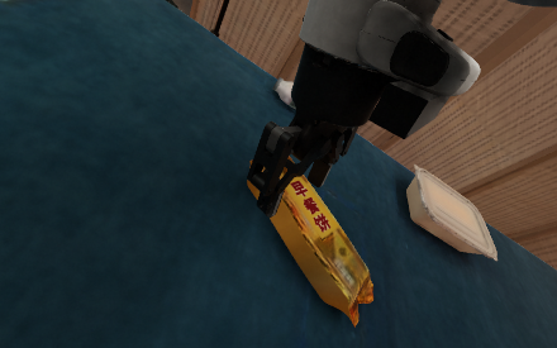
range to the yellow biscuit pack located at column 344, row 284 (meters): 0.24
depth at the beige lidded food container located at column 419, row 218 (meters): 0.43
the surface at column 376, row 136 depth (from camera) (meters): 0.92
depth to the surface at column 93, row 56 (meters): 0.29
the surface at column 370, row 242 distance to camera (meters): 0.36
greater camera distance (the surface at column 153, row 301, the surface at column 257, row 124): surface at column 257, row 124
